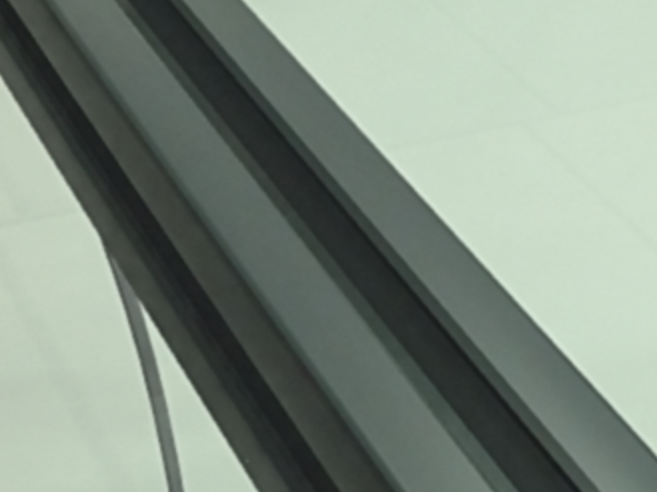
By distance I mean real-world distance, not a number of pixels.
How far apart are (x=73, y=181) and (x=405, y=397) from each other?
2.67 inches

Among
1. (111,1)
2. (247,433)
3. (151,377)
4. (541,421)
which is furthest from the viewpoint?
(151,377)

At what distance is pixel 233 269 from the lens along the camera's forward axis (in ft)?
0.512

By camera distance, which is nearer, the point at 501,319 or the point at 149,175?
the point at 501,319

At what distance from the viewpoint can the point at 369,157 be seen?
17.1cm

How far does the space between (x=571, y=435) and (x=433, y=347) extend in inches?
0.77

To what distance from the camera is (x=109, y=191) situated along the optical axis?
7.43 inches

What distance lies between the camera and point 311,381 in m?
0.144

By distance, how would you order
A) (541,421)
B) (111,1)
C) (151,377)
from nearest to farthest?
(541,421) → (111,1) → (151,377)

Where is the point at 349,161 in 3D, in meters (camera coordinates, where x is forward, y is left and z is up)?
(0.170, -0.002, 0.008)

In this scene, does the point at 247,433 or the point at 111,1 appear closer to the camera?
the point at 247,433

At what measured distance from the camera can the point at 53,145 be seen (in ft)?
0.668

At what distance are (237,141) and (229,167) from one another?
0.053 ft

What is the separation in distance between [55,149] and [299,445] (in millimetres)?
58

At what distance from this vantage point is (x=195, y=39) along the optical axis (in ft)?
0.649

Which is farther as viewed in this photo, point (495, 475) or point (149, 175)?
point (149, 175)

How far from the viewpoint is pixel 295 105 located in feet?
0.586

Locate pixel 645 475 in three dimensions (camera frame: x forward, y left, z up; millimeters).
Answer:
(135, -22, -16)

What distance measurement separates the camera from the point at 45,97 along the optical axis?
0.672ft

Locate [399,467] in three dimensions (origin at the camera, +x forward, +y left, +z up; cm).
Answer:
(13.5, -0.5, -1.6)

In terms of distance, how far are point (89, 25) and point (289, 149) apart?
0.097ft

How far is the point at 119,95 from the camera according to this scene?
0.589 feet
